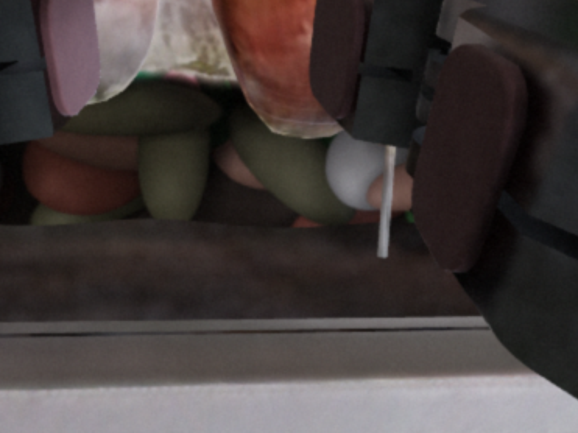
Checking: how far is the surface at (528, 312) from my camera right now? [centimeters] 6.3 centimetres
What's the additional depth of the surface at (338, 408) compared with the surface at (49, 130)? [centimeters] 6.4 centimetres
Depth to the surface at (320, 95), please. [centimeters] 13.2 centimetres
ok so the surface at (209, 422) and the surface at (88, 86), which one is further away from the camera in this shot the surface at (209, 422)
